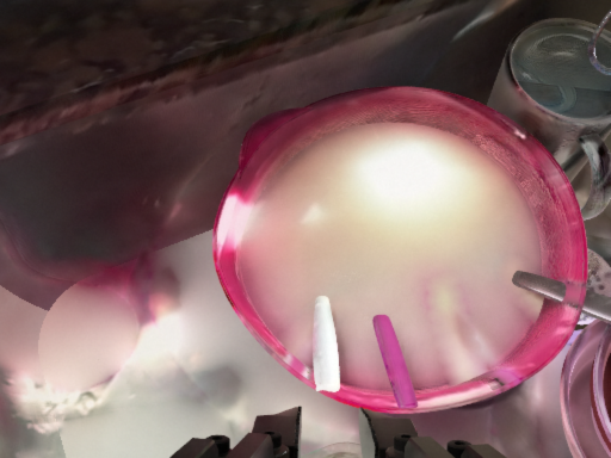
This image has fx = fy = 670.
Operator: Work out which of the pink basin at (407, 192) and the purple utensil at (396, 378) is closer to the camera.
Robot: The purple utensil is closer to the camera.
Operator: Work out which of point (377, 211) and the white utensil at (321, 357) is closer to the camera.
Robot: The white utensil at (321, 357) is closer to the camera.
Operator: 20 cm — is the grey utensil at (524, 282) closer than that to the camera? (Y/N)
Robot: N.
